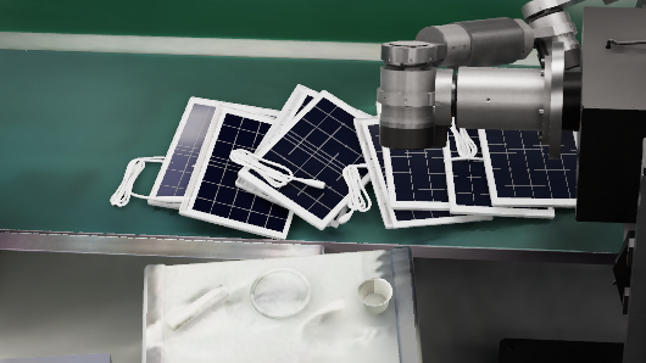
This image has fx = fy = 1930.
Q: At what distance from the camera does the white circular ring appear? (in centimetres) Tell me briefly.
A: 264 cm, roughly.
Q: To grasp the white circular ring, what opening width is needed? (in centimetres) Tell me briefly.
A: About 8 cm across.
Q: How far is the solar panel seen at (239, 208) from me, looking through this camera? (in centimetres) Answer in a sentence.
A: The solar panel seen at (239, 208) sits about 292 cm away.
